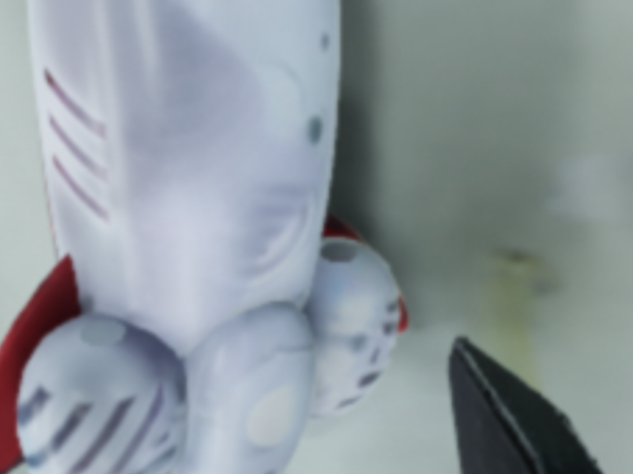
pixel 62,188 distance from lens (inches) = 5
pixel 160,132 vs pixel 414,168 nearer camera = pixel 160,132
pixel 355,458 depth value (inches) = 9
distance from camera to pixel 54,32 (inches) = 4
3D distance between pixel 54,32 and pixel 375,469 (inches) = 7
depth to pixel 283,57 (inches) = 5
viewer distance to pixel 375,469 (inches) = 10
est. distance pixel 62,188 to pixel 355,458 (inches) = 6
